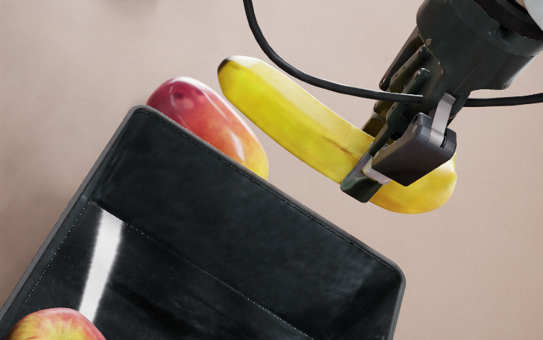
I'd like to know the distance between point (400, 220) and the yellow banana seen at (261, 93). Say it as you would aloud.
Thirty-eight centimetres
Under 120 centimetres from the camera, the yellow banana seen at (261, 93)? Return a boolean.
True
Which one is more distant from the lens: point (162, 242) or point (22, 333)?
Point (162, 242)
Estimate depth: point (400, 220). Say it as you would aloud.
One hundred fifteen centimetres
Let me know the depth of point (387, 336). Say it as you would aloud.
Eighty-seven centimetres
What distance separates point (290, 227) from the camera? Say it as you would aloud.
Ninety-two centimetres
